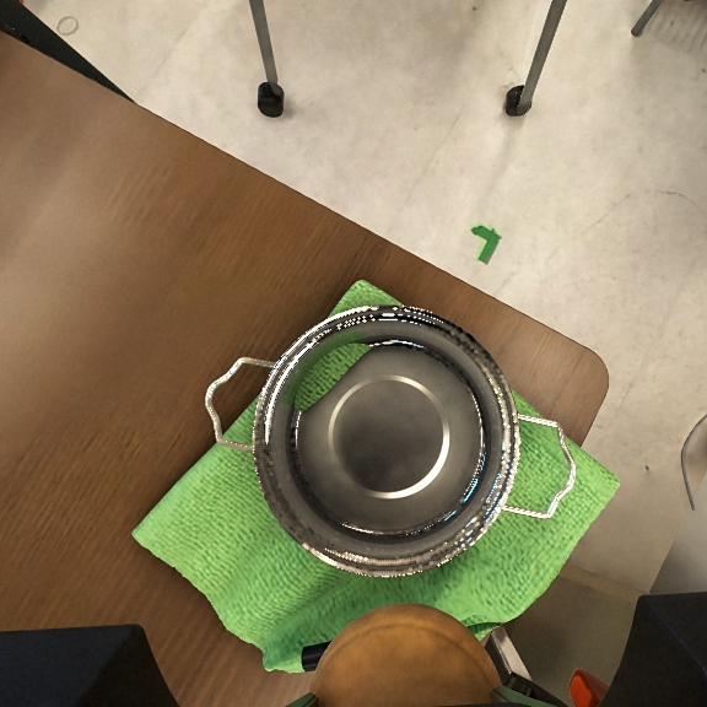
Report the distance the silver metal pot at (x=397, y=414) lies ahead of the fingertips along the gripper's heading. In cm, please. No need to be exact. Reply in plain English.
Along the tool axis, the silver metal pot at (x=397, y=414) sits beyond the tool tip by 8 cm.
how much up/down does the arm need to go, in the gripper's frame, to face the silver metal pot at (x=397, y=414) straight on
In cm, please. No need to be exact. Reply in plain English.
In the eye-in-hand camera, the up/down gap between the gripper's aim and the silver metal pot at (x=397, y=414) is 6 cm up.
